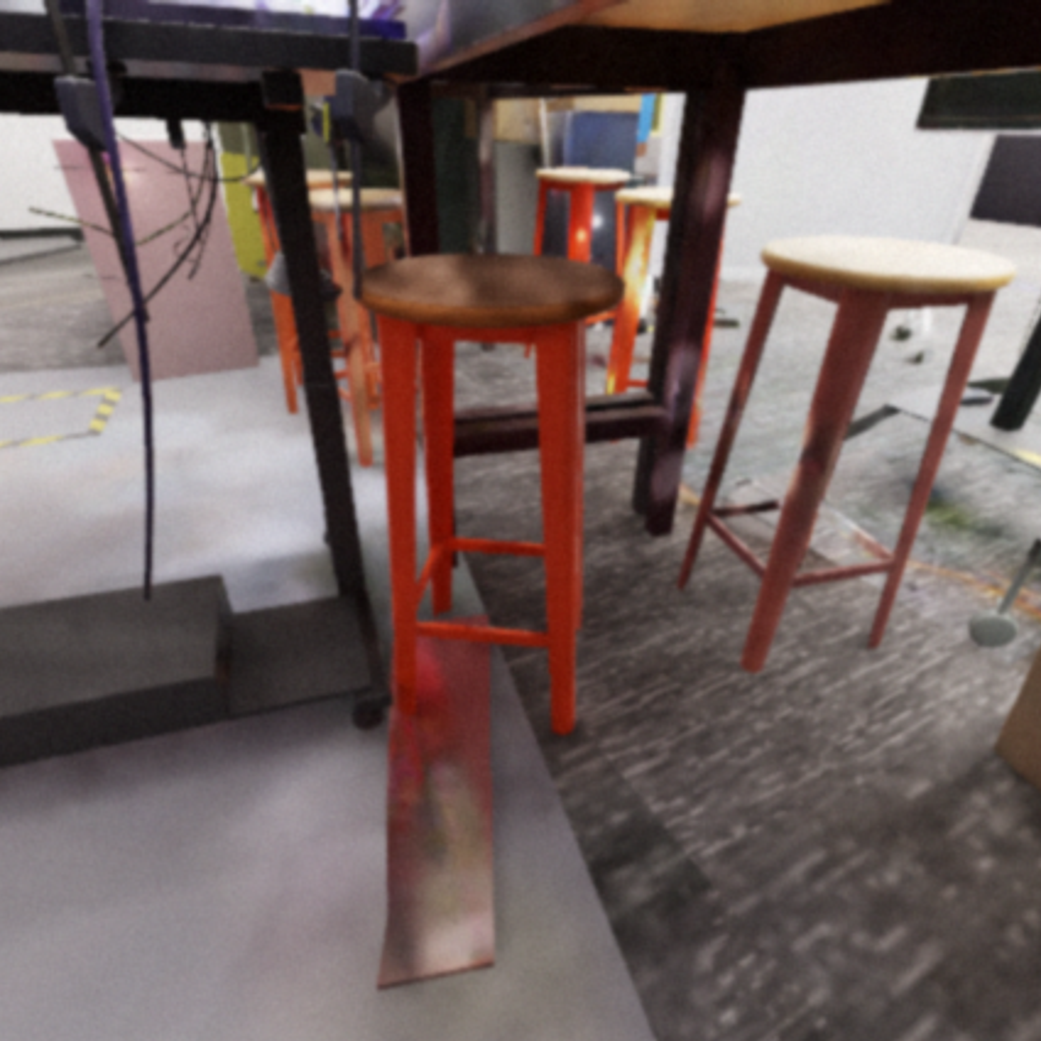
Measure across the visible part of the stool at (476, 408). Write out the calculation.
True size ≈ 54.5 cm
Endpoints: (450, 638), (495, 252)
Size in the image = √((495 - 450)² + (638 - 252)²) = 389 px
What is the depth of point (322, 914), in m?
0.81
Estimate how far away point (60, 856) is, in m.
0.87
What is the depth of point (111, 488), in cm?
171.1
